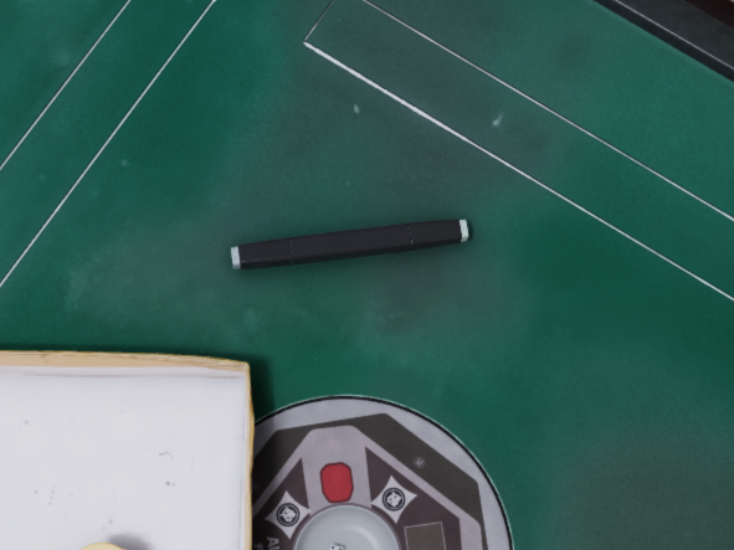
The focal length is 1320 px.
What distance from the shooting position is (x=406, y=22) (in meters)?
0.89

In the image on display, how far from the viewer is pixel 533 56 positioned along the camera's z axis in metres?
0.89

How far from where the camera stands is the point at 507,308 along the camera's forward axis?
32.84 inches

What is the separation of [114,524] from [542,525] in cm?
25.5

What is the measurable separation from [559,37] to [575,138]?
0.07 m

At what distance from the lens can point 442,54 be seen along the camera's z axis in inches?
34.69

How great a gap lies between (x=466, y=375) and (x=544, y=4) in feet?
0.86

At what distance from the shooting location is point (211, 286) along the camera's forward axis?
825 millimetres

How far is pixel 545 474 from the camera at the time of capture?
0.81m

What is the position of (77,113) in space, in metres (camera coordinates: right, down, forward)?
(-0.187, -0.104, 0.852)

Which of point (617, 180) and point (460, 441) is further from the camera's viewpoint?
point (617, 180)

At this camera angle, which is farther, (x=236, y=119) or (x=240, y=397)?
(x=236, y=119)

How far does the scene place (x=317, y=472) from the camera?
2.611ft

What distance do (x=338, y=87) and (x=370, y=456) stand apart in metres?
0.24

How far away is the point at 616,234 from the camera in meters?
0.85

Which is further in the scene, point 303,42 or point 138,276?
point 303,42

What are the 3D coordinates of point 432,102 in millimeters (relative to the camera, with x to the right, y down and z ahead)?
(43, -113, 871)
